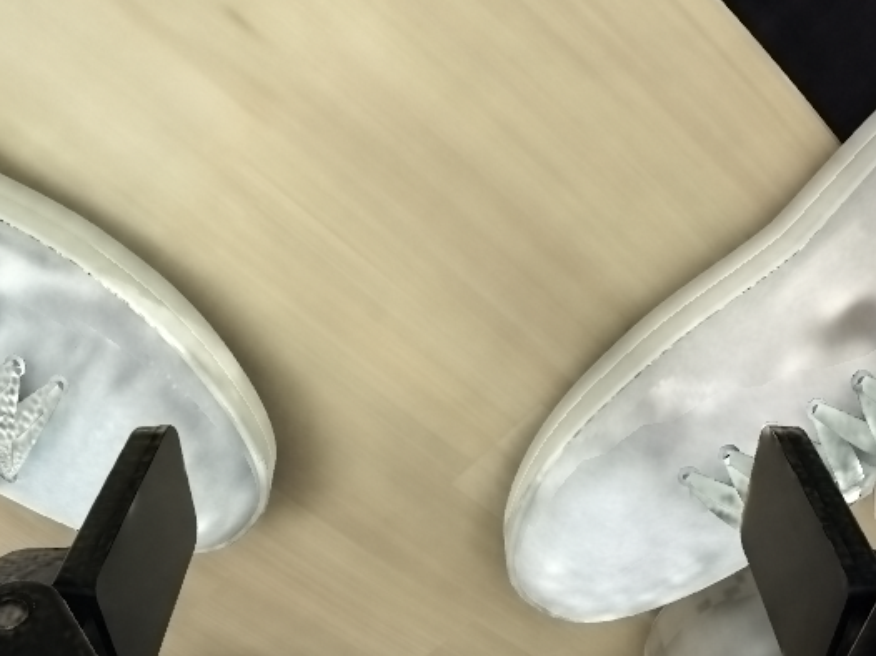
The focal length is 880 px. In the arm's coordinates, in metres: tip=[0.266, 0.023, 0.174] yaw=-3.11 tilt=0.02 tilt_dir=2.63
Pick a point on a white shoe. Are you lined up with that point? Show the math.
White shoe: pixel (642, 511)
Going straight down, the gripper lands at: (449, 213)
Offset right in the picture ≈ 0.051 m
Offset up in the picture ≈ -0.071 m
Picture right, in the arm's axes = (cos(yaw), sin(yaw)) = (cos(-3.11), sin(-3.11)) = (-1.000, -0.032)
Picture up, in the arm's axes = (-sin(yaw), cos(yaw)) = (0.032, -1.000)
Move = offset right * picture right + offset up * picture up = 0.051 * (-1.000, -0.032) + (-0.071) * (0.032, -1.000) = (-0.053, 0.069) m
Target = tip + move = (0.266, 0.023) + (-0.053, 0.069) = (0.213, 0.092) m
Distance to move = sqrt((-0.053)^2 + 0.069^2) = 0.087 m
Lined up (within 0.02 m)? 0.087 >= 0.02, so no
